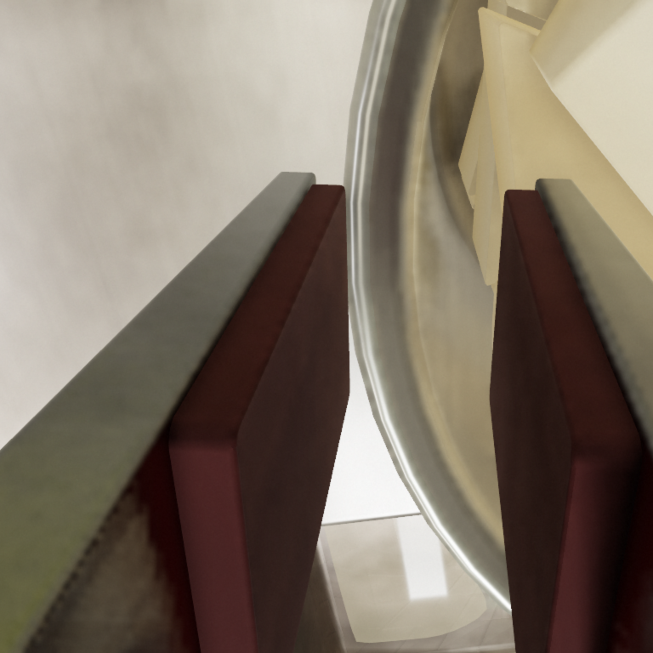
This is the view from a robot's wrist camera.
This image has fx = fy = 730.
- For the fingers to point straight at the surface at [572, 20], how much horizontal and vertical travel is needed?
- Jog 1.6cm to the right and 2.4cm up.
- What offset, measured in the gripper's frame, separates the fingertips from the surface at [473, 48]?
- It needs 0.9cm to the right, 1.2cm up and 12.2cm forward.
